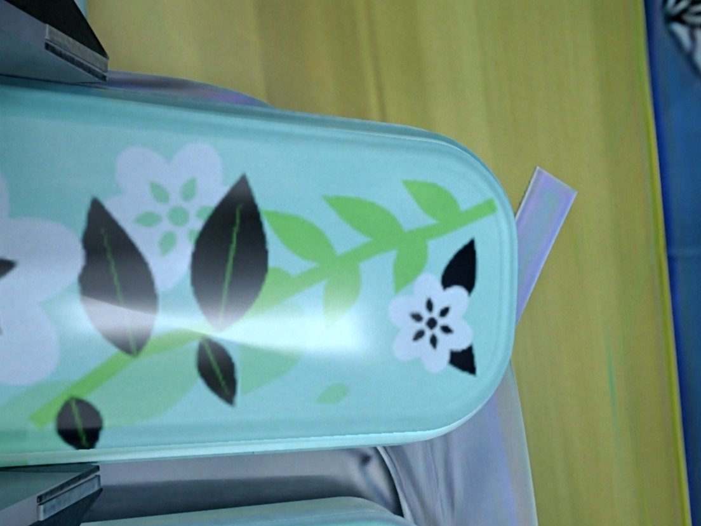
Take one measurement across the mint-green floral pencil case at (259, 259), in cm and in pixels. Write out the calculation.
Physical size ≈ 7.3 cm
Edge pixels: (259, 106), (259, 454)
Size in pixels = 454 − 106 = 348 px
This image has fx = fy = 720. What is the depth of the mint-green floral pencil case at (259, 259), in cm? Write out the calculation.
Distance from the camera = focal length × physical size ÷ size in pixels = 720 × 7.3 ÷ 348 = 15.1 cm
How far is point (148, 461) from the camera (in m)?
0.203
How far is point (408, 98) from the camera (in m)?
0.275
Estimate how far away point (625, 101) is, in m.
0.322
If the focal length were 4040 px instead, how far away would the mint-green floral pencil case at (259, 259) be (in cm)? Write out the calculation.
Distance from the camera = focal length × physical size ÷ size in pixels = 4040 × 7.3 ÷ 348 = 84.7 cm
